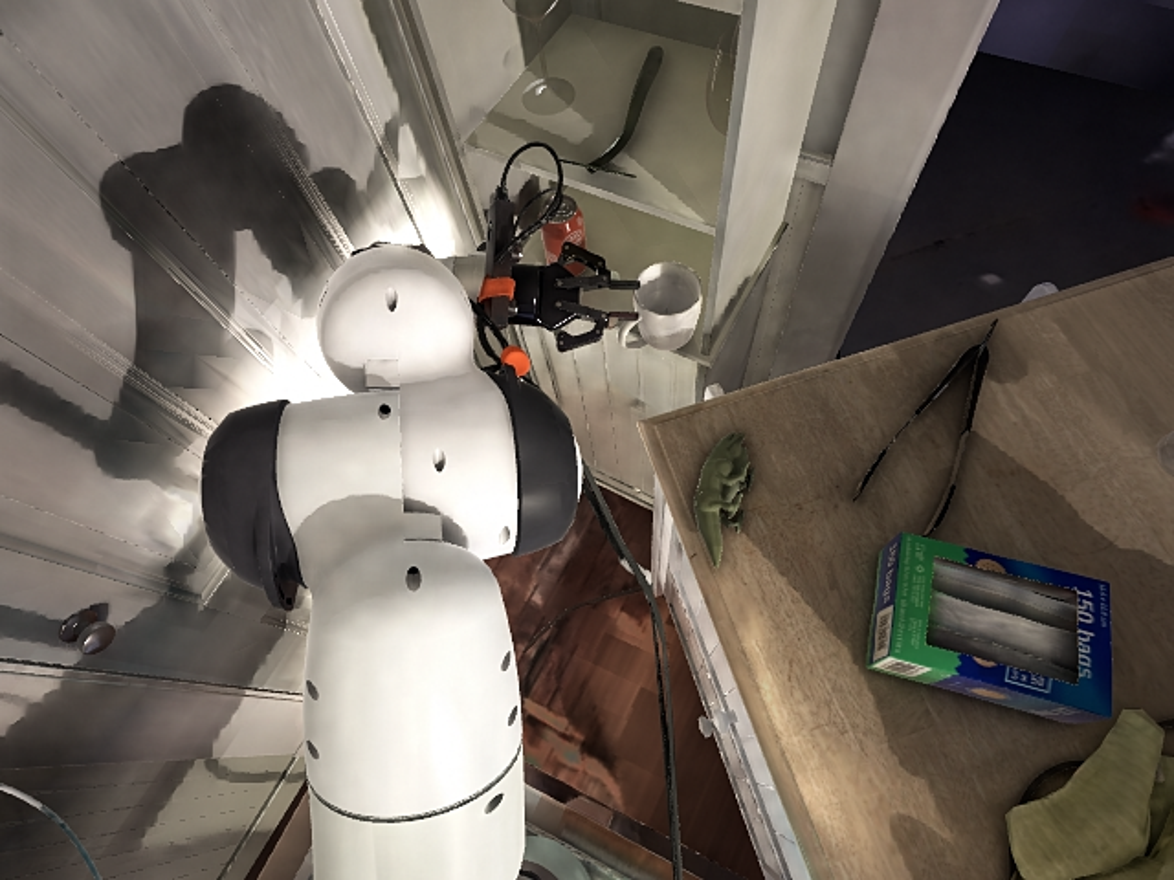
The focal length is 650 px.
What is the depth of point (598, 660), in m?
1.586
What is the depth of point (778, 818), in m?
0.771
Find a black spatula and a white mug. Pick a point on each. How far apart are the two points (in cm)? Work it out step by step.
Black spatula: at (635, 107), depth ≈ 78.9 cm
White mug: at (686, 299), depth ≈ 93.7 cm
Gap in the image plane ≈ 21.8 cm
Depth gap = 93.7 - 78.9 = 14.8 cm
Straight-line distance = √(gap in the image plane² + depth gap²) = √(21.8² + 14.8²) = 26.3 cm
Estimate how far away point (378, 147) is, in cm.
94.2
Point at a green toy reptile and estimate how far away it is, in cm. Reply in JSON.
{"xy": [707, 497], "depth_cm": 74.8}
